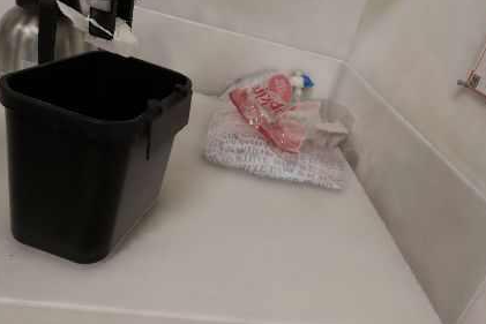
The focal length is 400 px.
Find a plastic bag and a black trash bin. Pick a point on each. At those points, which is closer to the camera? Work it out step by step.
Plastic bag: pixel (299, 128), depth ≈ 66.4 cm
Black trash bin: pixel (76, 129), depth ≈ 32.4 cm
Depths: 32.4 < 66.4
Answer: black trash bin
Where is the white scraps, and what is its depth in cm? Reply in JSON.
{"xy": [129, 44], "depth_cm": 38.3}
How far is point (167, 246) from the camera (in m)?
0.455
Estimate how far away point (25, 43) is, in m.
0.656
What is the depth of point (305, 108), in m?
0.671
